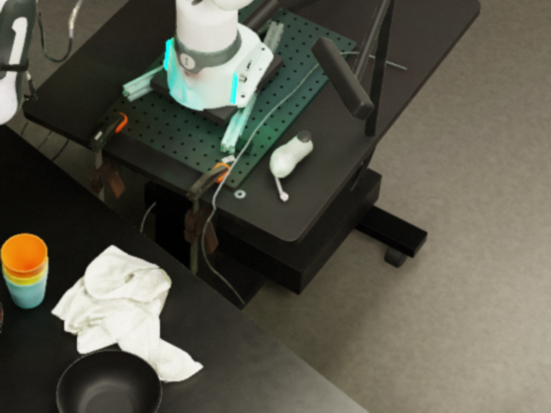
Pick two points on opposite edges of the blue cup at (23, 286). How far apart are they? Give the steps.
Real size ≈ 6.3 cm
Edge pixels: (7, 288), (45, 285)
Size in pixels = √((45 - 7)² + (288 - 285)²) = 38 px
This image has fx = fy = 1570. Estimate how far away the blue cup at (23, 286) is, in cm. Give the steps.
Distance from the camera = focal length × real size / size in pixels = 1570 × 6.3 / 38 = 260.3 cm
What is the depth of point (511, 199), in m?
4.010
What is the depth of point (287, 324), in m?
3.675
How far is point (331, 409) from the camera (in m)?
2.680
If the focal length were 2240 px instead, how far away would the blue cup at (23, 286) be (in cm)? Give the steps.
Distance from the camera = focal length × real size / size in pixels = 2240 × 6.3 / 38 = 371.4 cm
